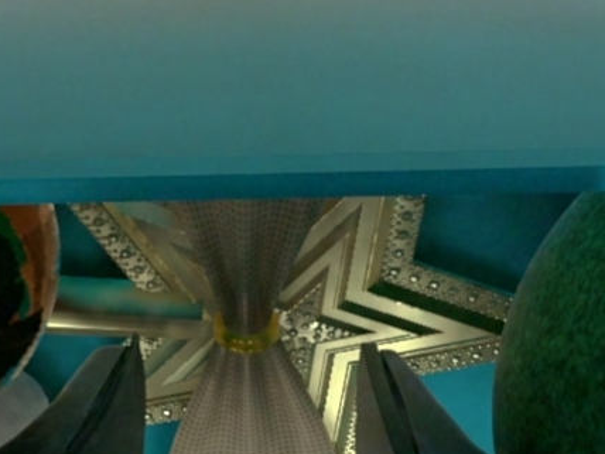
the spot at <376, 289> depth estimate (millimeters): 156
the spot at <146, 443> vs the spot at <26, 143> farther: spot at <146, 443>
camera-to-spot at <51, 16> distance (millimeters): 124
the spot at <33, 423> depth beyond the spot at <108, 156> (millimeters): 21
camera-to-spot at <118, 132> distance (millimeters): 95
Euclidean distance the spot at <118, 132> to the spot at <51, 16> (millimeters): 35
